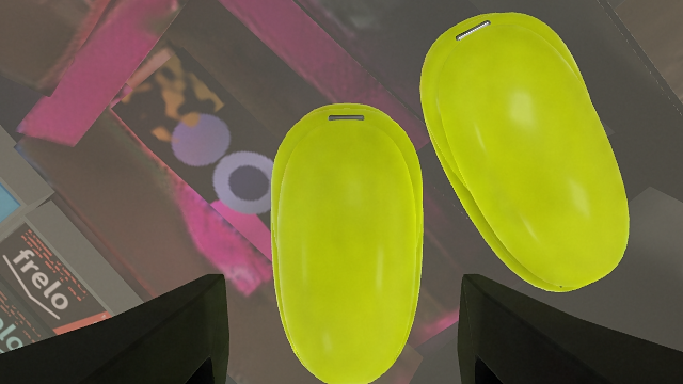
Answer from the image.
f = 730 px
The yellow oval block at (334, 252) lies at roughly 13.2 centimeters from the camera.
Pixel (548, 379) lies at roughly 7.2 centimeters from the camera.
The depth offset of pixel (604, 224) relative to pixel (133, 319) is 5.0 centimeters.
The distance from the camera to pixel (322, 290) is 13.3 centimeters.
